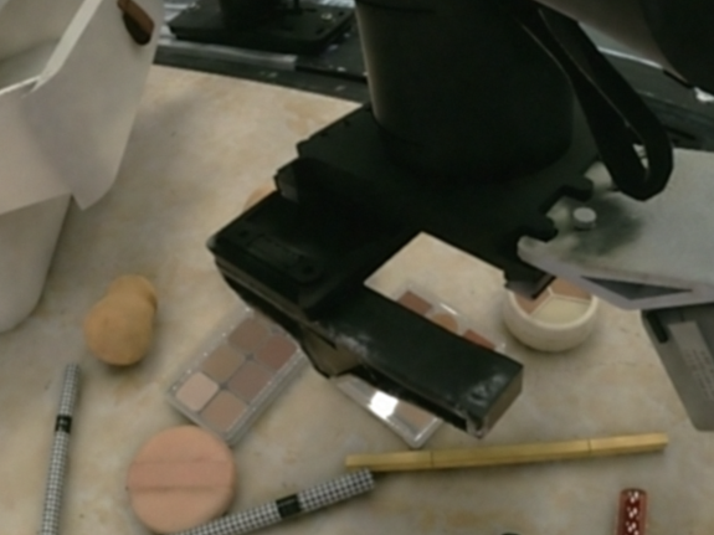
Q: What's the camera depth reading for the houndstooth pen located at (207, 533)?
A: 25.6 centimeters
Q: How far off is the gold pencil located at (524, 452) from the houndstooth pen located at (207, 533)?
A: 15.0 centimeters
Q: Roughly how far is the pink makeup puff located at (204, 481) from the point at (712, 243) in the actual scene?
A: 24.1 centimeters
Q: How much farther away does the pink makeup puff located at (204, 481) sit than the point at (712, 243)?
A: 16.0 centimeters
Q: how far apart the point at (328, 129) and the point at (645, 345)
A: 20.8 centimeters
